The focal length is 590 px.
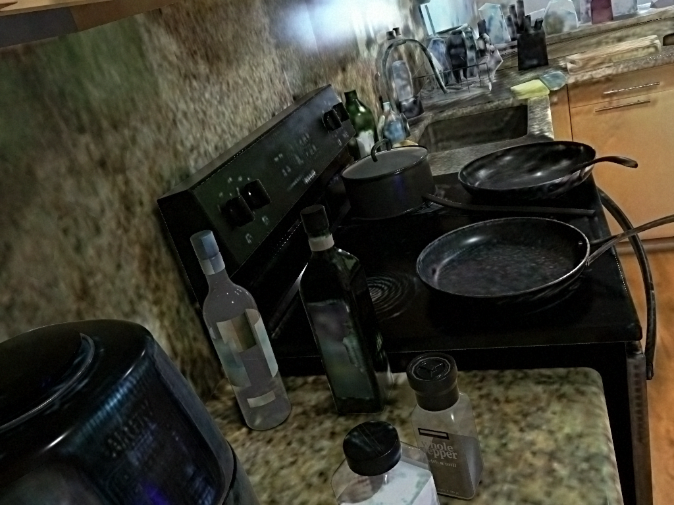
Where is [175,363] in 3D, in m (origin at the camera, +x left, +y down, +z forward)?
(0.253, 0.174, 0.920)

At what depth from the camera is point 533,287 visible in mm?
923

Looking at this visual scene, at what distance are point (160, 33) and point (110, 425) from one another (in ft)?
2.429

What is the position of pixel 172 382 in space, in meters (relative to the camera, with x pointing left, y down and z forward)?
(0.144, 0.113, 0.513)

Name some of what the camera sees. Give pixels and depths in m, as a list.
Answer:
- dark green glass bottle (349,318): 0.774 m
- clear bottle (232,320): 0.790 m
- black frying pan (517,260): 1.012 m
- pot (368,193): 1.329 m

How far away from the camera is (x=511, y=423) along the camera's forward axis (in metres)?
0.757

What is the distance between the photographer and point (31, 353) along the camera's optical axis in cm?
49.3

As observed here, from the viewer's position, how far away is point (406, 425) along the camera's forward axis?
0.803 m

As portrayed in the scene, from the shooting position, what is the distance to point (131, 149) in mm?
878

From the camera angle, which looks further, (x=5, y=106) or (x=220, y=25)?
(x=220, y=25)

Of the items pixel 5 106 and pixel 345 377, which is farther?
pixel 345 377

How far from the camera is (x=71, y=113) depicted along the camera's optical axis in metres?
0.775

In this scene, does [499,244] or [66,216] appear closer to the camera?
[66,216]

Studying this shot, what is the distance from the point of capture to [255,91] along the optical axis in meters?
1.281

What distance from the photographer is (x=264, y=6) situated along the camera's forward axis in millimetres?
1376

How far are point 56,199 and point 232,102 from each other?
0.526 m

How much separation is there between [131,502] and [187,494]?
0.054 metres

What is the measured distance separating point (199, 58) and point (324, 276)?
56.0 cm
